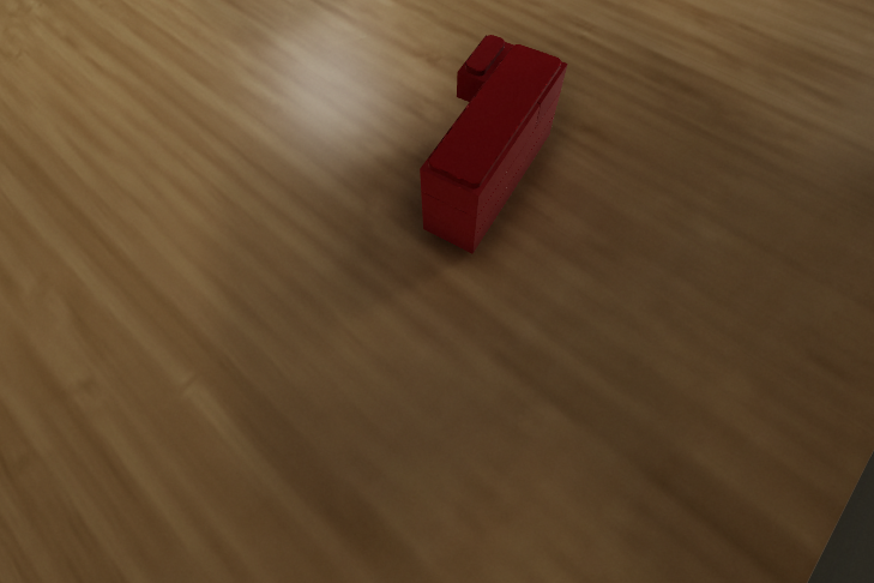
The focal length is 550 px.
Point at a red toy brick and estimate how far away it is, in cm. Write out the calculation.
Location: (459, 215)
Opposite edges: (449, 242), (525, 46)
Apparent size = sqrt((525 - 449)^2 + (242 - 46)^2) = 210 px
Physical size: about 5.5 cm
Distance = focal length * physical size / apparent size = 550 * 5.5 / 210 = 14.4 cm
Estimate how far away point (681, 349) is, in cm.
13.3
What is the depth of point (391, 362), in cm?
13.9
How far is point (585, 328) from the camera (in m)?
0.14
